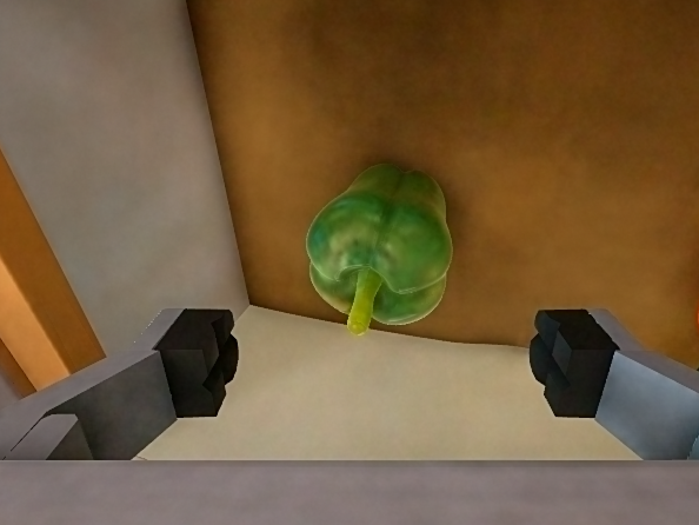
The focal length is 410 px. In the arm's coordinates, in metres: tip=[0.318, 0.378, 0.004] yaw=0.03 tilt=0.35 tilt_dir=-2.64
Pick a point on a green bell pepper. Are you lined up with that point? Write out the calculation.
Green bell pepper: at (366, 245)
Where the gripper would land: (408, 271)
Error right in the image ≈ -0.014 m
Error up in the image ≈ 0.005 m
Image right, in the arm's axes = (cos(yaw), sin(yaw)) = (cos(0.03), sin(0.03)) = (1.000, 0.030)
Image up, in the arm's axes = (-sin(yaw), cos(yaw)) = (-0.030, 1.000)
Move = error right × image right + error up × image up = -0.014 × (1.000, 0.030) + 0.005 × (-0.030, 1.000) = (-0.014, 0.005) m
Target = tip + move = (0.318, 0.378) + (-0.014, 0.005) = (0.304, 0.383) m
Length of the move = √((-0.014)² + 0.005²) = 0.015 m
Lined up (within 0.02 m)? 0.015 < 0.02, so yes
